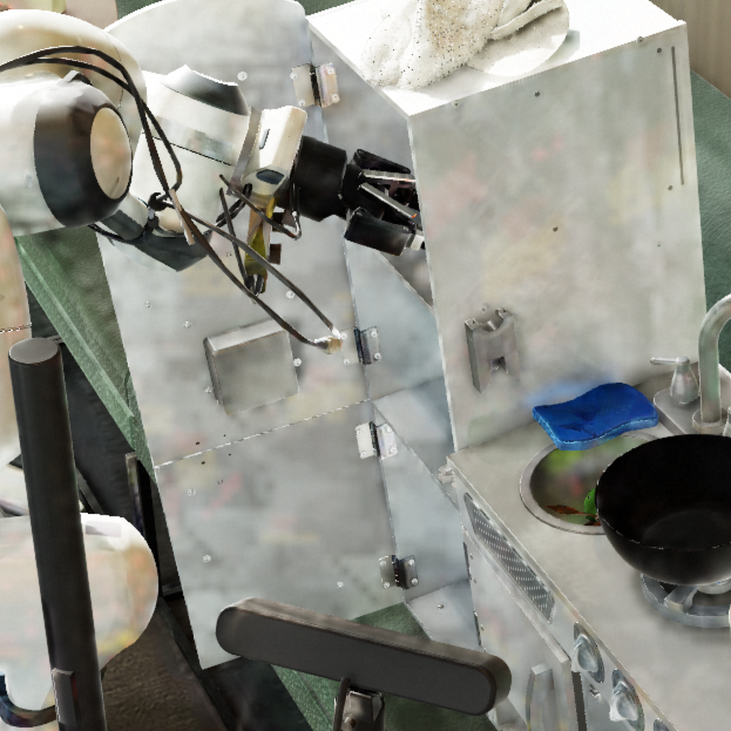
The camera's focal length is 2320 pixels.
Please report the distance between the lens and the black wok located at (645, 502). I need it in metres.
around 2.1 metres
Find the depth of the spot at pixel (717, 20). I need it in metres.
around 3.0 metres
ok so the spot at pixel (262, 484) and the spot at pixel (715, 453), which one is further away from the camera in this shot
the spot at pixel (262, 484)
